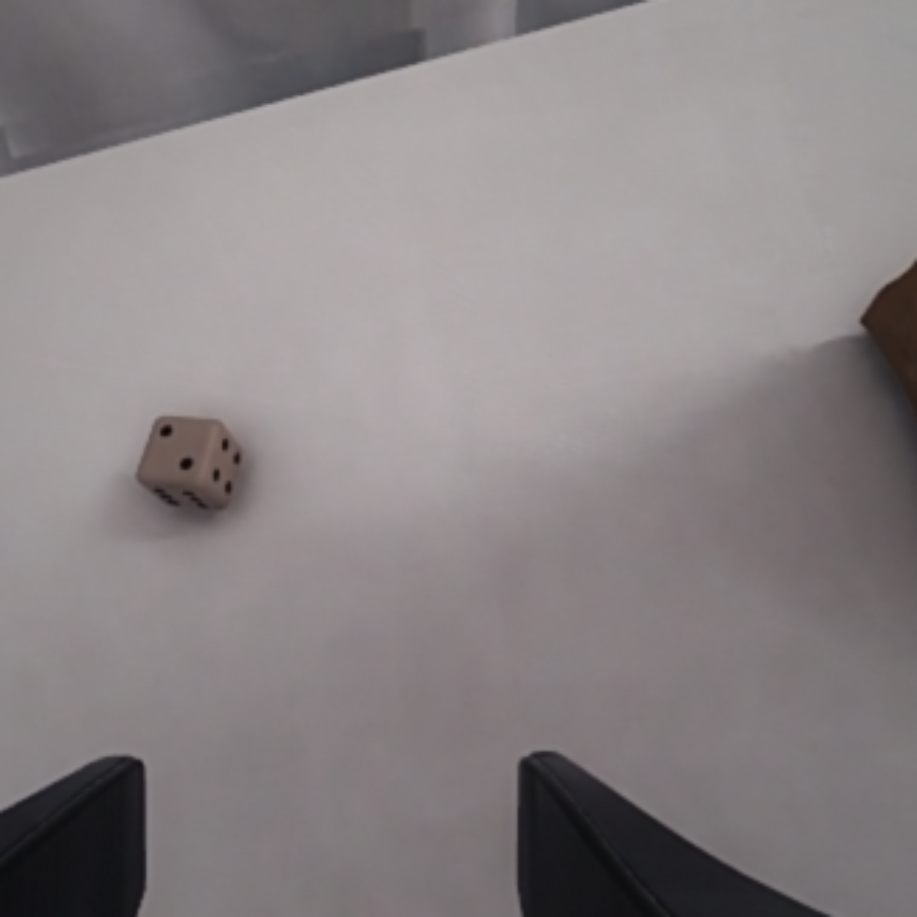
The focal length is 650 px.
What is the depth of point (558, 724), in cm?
21.1
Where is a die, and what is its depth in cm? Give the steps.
Location: (178, 445)
Edges: (143, 448), (236, 475)
Span in the image = √((236 − 143)² + (475 − 448)²) = 97 px
True span ≈ 3.7 cm
Depth = focal length × true span / span in the image = 650 × 3.7 / 97 = 24.8 cm
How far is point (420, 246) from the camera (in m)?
0.319
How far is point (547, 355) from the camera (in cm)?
27.8
